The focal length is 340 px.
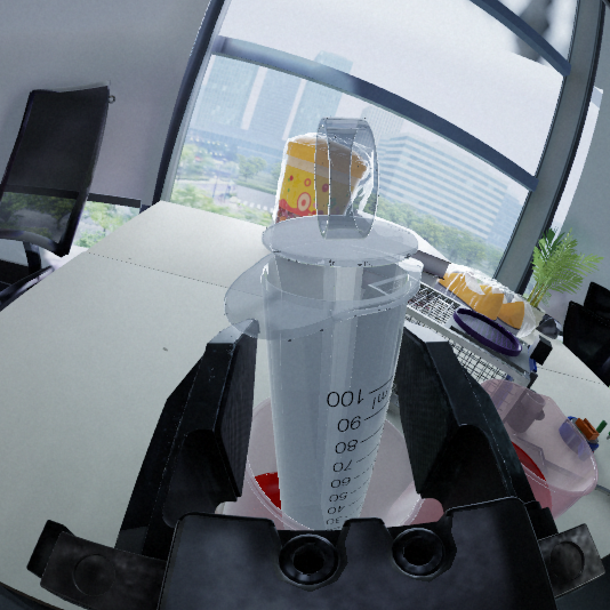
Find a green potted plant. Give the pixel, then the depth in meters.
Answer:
(548,278), 0.734 meters

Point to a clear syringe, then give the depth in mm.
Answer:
(322, 436), 89 mm

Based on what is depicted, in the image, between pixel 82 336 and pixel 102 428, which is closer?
pixel 102 428

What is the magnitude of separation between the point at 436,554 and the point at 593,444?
52.4cm

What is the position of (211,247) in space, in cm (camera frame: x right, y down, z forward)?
(-16.1, -10.0, 57.3)

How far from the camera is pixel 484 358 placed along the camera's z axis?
25.9 cm

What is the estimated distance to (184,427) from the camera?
0.179 ft

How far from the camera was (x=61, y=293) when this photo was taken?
304mm

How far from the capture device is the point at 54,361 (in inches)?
8.77

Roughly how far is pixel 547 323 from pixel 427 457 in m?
1.045

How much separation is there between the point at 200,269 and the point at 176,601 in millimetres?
484

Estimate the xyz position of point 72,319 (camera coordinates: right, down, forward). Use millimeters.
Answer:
(-223, 13, 277)

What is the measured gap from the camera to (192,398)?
6.1 cm

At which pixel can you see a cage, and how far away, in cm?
(521,370), 25.7 cm

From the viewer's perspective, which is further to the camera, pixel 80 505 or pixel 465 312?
pixel 465 312

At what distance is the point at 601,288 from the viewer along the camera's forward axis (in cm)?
109.8

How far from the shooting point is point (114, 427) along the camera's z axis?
0.198 metres

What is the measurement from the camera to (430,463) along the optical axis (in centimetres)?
6.3

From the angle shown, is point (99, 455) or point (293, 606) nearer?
point (293, 606)

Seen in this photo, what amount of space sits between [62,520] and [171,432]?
153 mm
